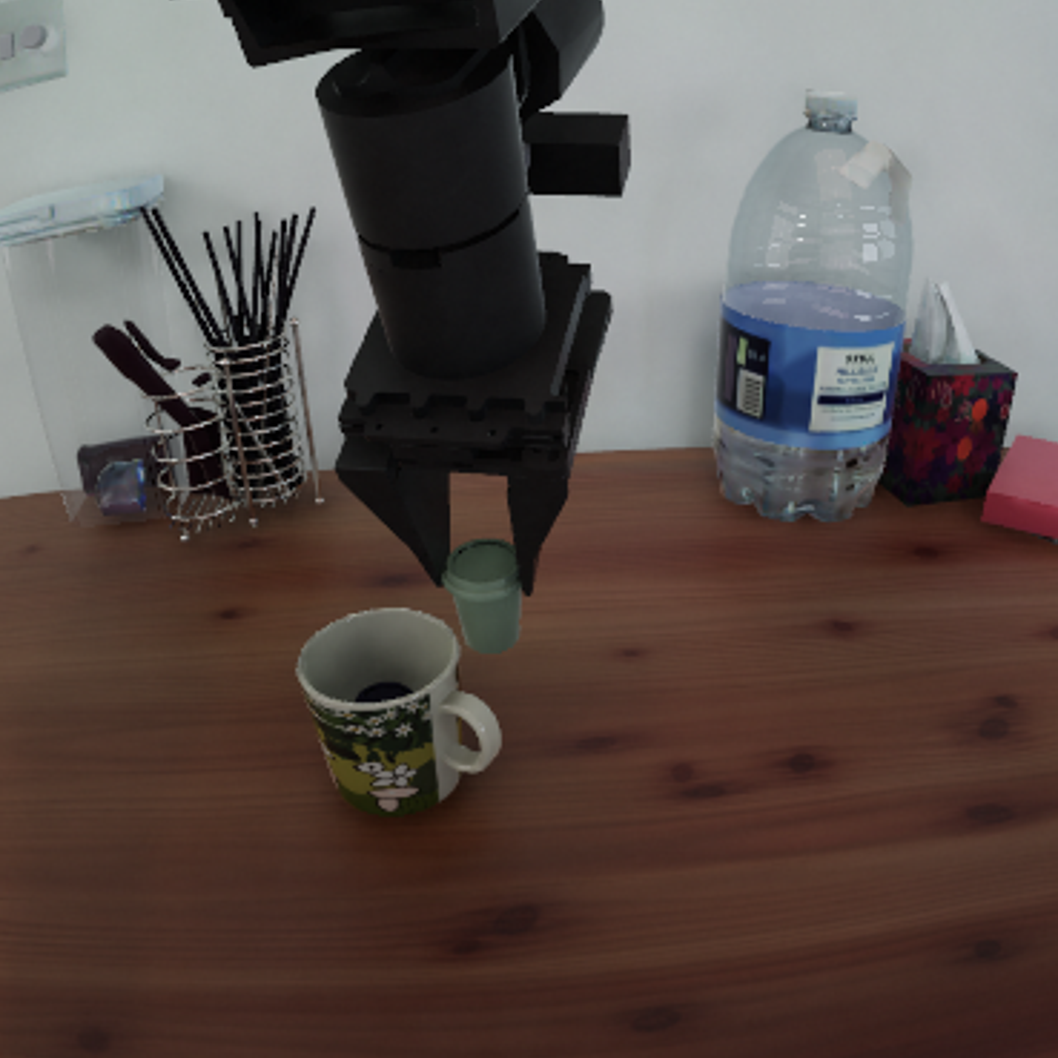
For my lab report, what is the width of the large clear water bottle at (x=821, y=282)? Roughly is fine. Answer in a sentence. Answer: From the image, the width of the large clear water bottle at (x=821, y=282) is estimated at 14 centimetres.
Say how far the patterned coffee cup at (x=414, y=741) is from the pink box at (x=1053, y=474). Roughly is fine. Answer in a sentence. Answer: The distance of the patterned coffee cup at (x=414, y=741) from the pink box at (x=1053, y=474) is about 59 centimetres.
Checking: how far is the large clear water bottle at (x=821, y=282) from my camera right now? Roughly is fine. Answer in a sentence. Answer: Looking through the camera, the large clear water bottle at (x=821, y=282) is about 62 centimetres away.
